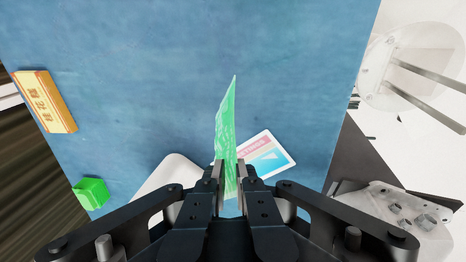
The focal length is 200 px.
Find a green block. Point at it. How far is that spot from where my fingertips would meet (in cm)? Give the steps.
Where the fingertips would meet: at (229, 174), depth ~ 15.1 cm
Green block: at (83, 189), depth ~ 45.8 cm
Forward = object depth - fingertip depth = 45.8 - 15.1 = 30.7 cm
Right of the fingertips ~ -34.0 cm
Down from the fingertips ~ 10.3 cm
Distance = sqrt(forward**2 + right**2 + down**2) = sqrt(30.7**2 + (-34.0)**2 + 10.3**2) = 47.0 cm
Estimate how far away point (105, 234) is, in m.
0.073
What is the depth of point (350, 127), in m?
0.579
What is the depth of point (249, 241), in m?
0.069
